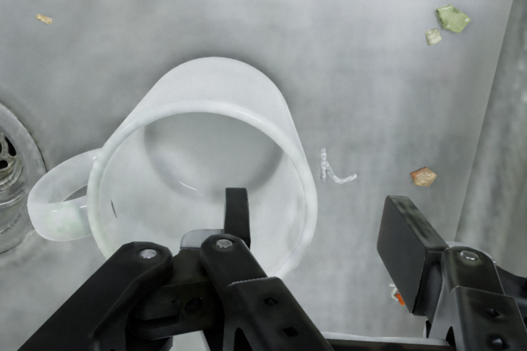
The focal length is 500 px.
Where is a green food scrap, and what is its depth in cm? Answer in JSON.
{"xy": [452, 22], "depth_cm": 24.3}
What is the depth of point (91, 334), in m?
0.091
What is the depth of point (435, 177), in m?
0.276
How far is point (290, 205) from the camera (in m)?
0.213
